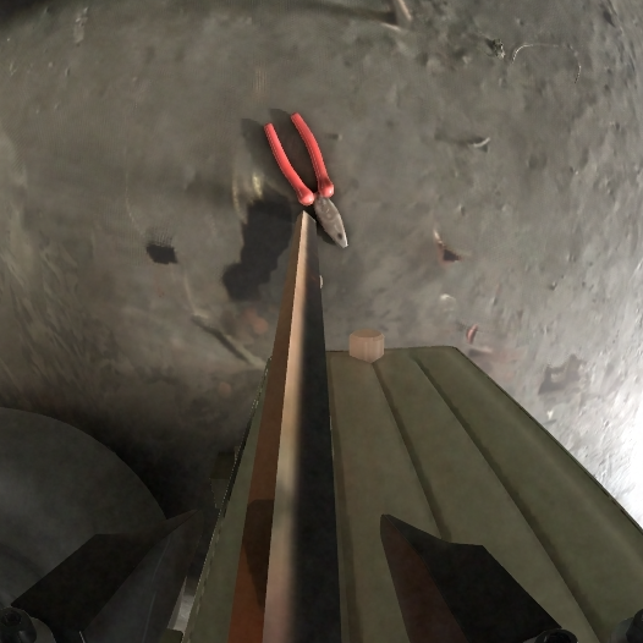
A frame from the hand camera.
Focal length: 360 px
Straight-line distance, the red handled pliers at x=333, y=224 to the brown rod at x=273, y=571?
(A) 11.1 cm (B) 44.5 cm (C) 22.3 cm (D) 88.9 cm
B
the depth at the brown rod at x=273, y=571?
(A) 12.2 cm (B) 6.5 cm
B
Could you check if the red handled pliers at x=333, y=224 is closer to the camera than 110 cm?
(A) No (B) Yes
B
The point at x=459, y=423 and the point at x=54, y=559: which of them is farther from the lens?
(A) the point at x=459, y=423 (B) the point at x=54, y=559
B
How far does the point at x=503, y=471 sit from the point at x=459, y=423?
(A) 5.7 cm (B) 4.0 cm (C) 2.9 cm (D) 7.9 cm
A
